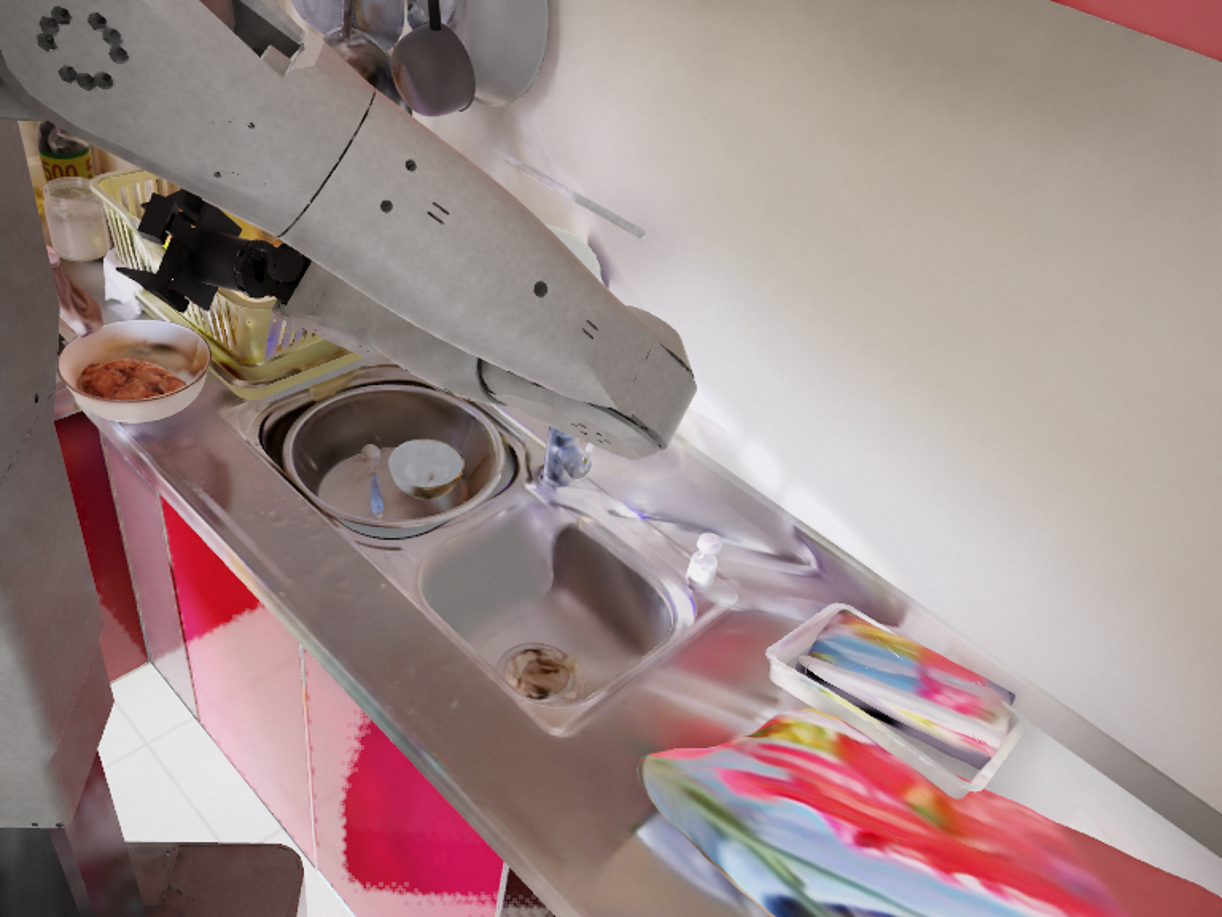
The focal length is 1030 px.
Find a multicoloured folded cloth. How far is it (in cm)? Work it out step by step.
Pixel: (836, 659)
Endpoints: (814, 640), (1005, 735)
Size in the image = √((1005 − 814)² + (735 − 640)²) = 213 px
Real size ≈ 23.5 cm
Depth = focal length × real size / size in the image = 1030 × 23.5 / 213 = 113.6 cm
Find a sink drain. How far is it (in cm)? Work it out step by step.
Pixel: (548, 677)
Endpoints: (521, 675), (569, 675)
Size in the image = 569 − 521 = 48 px
Real size ≈ 6.5 cm
Depth = focal length × real size / size in the image = 1030 × 6.5 / 48 = 139.5 cm
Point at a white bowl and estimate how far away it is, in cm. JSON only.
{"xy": [107, 344], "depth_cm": 148.3}
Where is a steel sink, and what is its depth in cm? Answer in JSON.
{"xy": [573, 548], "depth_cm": 147.3}
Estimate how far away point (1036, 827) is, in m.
1.077
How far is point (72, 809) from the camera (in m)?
1.005
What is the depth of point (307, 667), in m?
1.315
